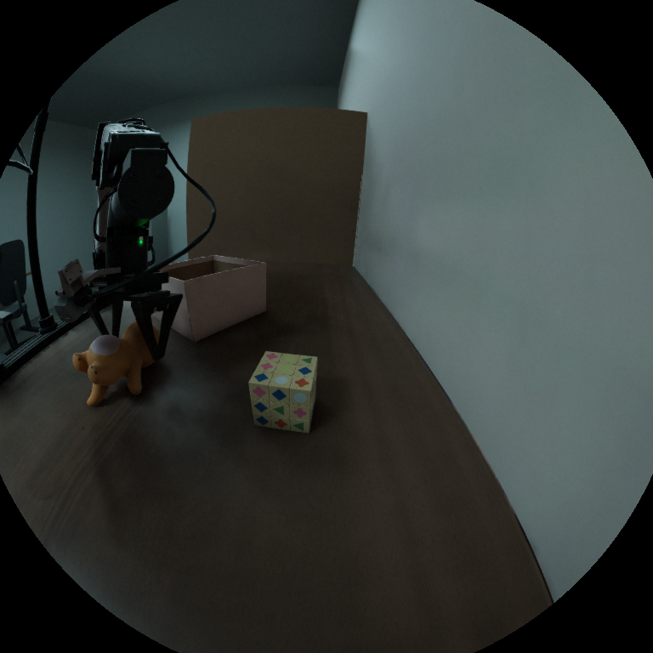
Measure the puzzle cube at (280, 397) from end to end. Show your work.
Real span ≈ 7.6 cm
Endpoints: (277, 428), (285, 353)
Apparent span = √((285 - 277)² + (428 - 353)²) = 75 px
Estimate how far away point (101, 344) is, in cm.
19.7
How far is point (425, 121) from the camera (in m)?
0.311
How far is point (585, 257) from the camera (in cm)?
9.8
